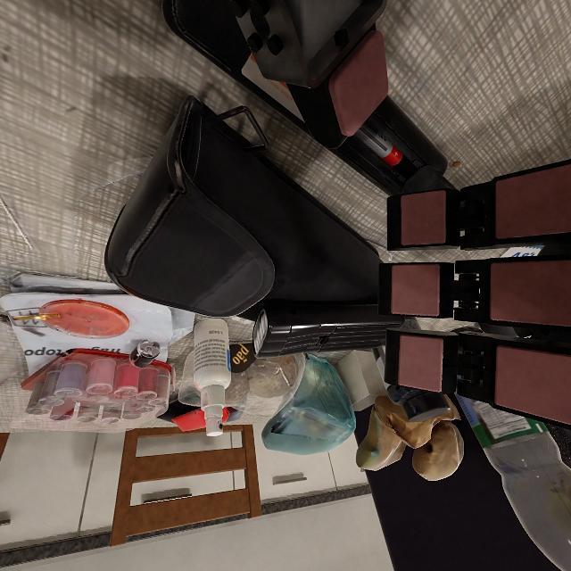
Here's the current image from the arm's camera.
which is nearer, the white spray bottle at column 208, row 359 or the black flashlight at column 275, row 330 That's the black flashlight.
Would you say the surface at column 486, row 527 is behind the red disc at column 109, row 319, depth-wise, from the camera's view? yep
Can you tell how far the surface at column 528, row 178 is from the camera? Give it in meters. Its depth is about 0.114 m.
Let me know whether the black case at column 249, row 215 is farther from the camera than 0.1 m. yep
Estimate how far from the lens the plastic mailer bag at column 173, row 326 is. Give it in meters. I'd say 0.311 m.
